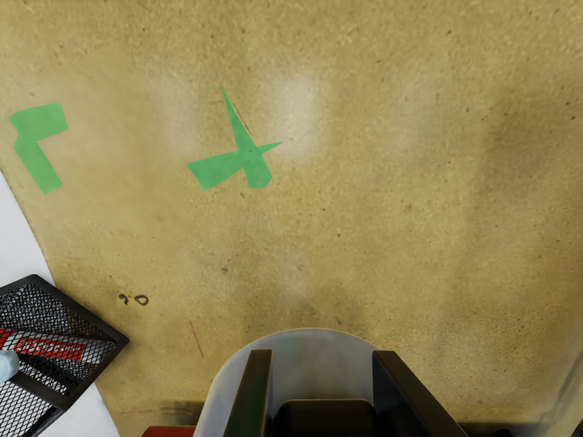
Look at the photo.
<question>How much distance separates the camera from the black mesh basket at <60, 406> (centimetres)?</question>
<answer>14.3</answer>
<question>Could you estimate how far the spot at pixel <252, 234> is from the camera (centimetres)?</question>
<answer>16.6</answer>
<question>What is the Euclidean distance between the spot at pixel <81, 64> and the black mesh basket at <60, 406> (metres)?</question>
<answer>0.254</answer>
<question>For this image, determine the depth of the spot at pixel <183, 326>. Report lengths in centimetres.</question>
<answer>19.6</answer>
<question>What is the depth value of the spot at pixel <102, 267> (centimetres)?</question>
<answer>17.8</answer>
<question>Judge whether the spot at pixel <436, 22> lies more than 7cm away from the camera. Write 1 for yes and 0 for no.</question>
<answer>1</answer>
